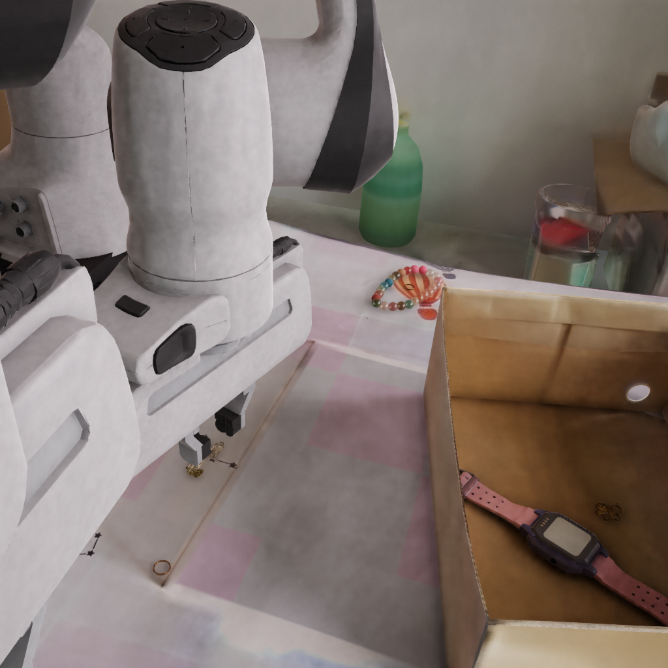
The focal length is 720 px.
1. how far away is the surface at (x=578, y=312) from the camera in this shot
0.623 meters
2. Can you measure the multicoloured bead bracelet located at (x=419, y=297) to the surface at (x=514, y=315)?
0.197 meters
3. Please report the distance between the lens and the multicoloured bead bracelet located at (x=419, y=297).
0.812 meters
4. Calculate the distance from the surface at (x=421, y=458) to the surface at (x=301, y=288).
0.193 meters
